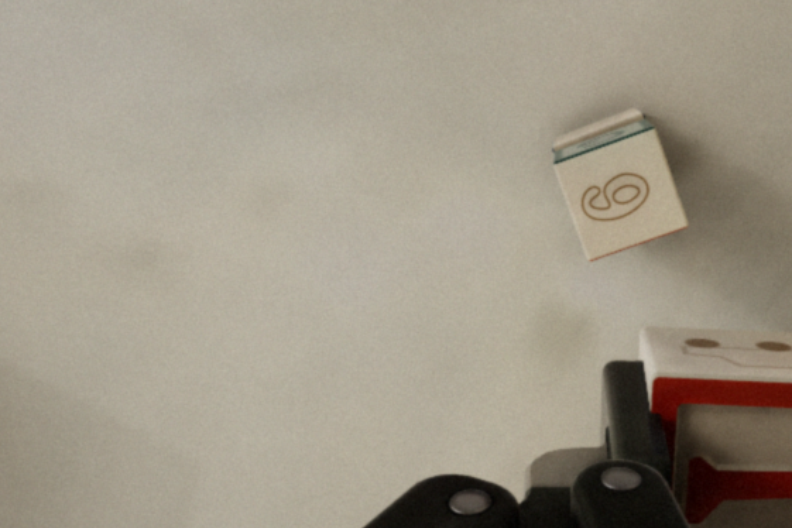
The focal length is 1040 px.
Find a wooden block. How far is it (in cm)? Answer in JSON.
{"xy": [619, 185], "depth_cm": 28.6}
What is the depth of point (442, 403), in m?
0.36
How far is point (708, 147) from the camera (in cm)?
34.4
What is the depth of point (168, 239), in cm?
35.5
